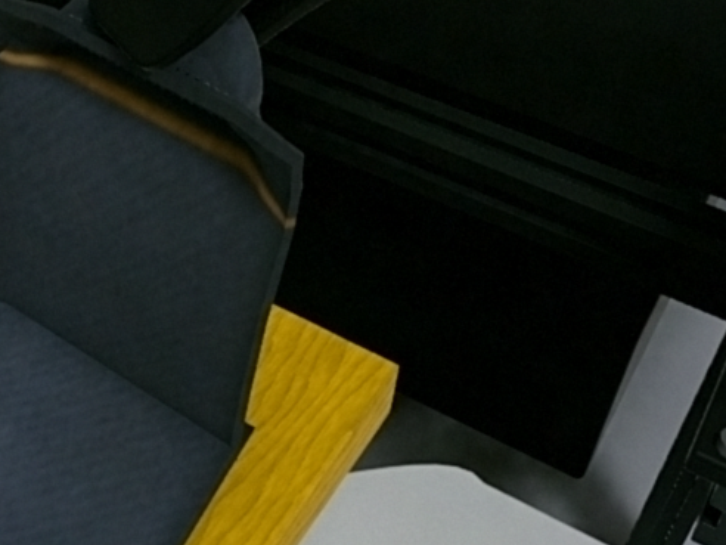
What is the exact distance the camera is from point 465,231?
2.815ft

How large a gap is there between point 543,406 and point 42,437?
25.81 inches

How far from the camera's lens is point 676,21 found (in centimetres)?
60.4

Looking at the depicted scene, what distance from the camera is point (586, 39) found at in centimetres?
58.5

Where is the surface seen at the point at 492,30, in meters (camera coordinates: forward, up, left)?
(0.582, 0.116, -0.061)

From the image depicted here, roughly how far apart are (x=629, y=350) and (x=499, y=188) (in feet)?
1.07

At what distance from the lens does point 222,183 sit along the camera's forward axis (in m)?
0.23

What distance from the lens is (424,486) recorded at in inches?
16.10

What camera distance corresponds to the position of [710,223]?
0.51 meters

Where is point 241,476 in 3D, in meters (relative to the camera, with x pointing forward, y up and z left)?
(0.298, -0.050, 0.030)

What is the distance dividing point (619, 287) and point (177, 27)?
0.66 metres

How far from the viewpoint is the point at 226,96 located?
21.9 cm

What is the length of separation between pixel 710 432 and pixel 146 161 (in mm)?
213

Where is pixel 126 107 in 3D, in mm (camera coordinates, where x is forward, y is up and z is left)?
(238, 33, 48)

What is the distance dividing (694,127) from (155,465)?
35.8cm

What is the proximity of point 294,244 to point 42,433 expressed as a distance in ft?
2.11

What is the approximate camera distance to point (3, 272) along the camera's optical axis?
27.0cm

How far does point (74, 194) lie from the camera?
0.810 ft
